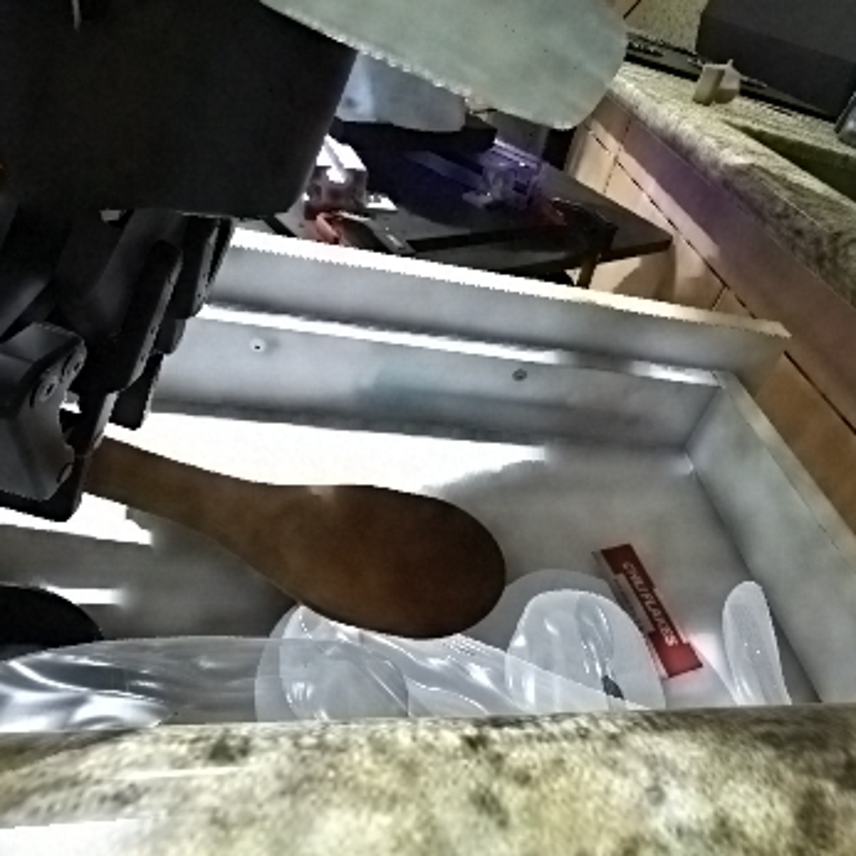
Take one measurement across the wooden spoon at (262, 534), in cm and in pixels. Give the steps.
Real size ≈ 14.9 cm
Edge pixels: (109, 501), (504, 586)
Apparent size = √((504 − 109)² + (586 − 501)²) = 404 px
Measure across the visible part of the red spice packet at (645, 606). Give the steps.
Real size ≈ 6.5 cm
Edge pixels: (612, 546), (682, 675)
Apparent size = √((682 − 612)² + (675 − 546)²) = 147 px
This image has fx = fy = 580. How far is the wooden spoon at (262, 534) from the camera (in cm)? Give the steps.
Distance = focal length × real size ÷ apparent size = 580 × 14.9 ÷ 404 = 21.4 cm
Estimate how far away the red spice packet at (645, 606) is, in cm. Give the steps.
Distance = focal length × real size ÷ apparent size = 580 × 6.5 ÷ 147 = 25.6 cm
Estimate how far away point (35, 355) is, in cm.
11.0
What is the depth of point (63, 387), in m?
0.122
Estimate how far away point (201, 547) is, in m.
0.235
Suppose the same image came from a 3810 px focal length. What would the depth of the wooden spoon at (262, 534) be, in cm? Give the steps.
Distance = focal length × real size ÷ apparent size = 3810 × 14.9 ÷ 404 = 140.5 cm
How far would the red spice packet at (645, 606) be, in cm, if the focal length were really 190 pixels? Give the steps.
Distance = focal length × real size ÷ apparent size = 190 × 6.5 ÷ 147 = 8.4 cm
